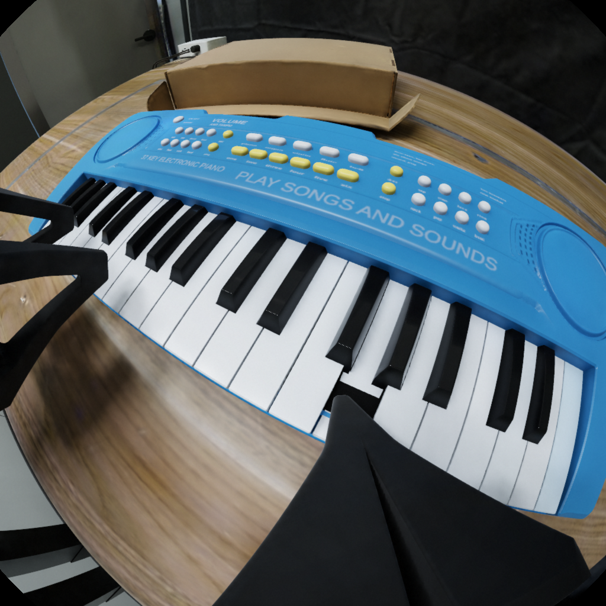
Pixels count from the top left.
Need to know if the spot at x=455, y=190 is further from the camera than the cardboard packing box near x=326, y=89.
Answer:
no
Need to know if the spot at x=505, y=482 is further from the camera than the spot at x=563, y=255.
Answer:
no
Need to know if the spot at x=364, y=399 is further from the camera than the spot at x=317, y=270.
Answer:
no
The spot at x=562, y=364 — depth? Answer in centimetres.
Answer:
8.5
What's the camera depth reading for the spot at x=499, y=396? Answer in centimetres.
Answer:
8.1
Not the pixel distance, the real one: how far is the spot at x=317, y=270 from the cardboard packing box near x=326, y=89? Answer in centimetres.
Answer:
25.2
